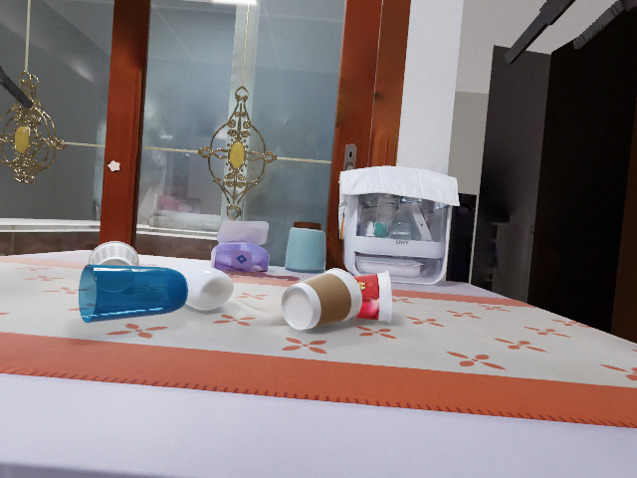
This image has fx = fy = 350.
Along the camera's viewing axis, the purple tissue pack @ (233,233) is 0.883 metres out.
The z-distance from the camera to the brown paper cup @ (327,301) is 0.416 metres.
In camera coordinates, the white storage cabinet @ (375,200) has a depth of 1.050 metres.
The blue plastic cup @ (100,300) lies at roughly 0.361 metres from the camera.
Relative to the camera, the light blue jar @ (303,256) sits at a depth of 0.946 metres.
